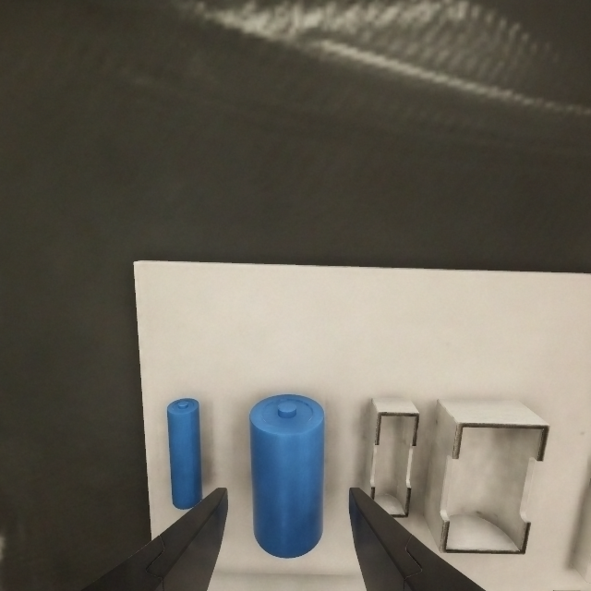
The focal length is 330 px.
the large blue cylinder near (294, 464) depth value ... 13.1 cm
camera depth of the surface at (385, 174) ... 14.6 cm
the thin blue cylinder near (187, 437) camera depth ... 15.0 cm
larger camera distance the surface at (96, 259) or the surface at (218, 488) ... the surface at (96, 259)
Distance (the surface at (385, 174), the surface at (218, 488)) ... 14.7 cm
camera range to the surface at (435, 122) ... 14.2 cm
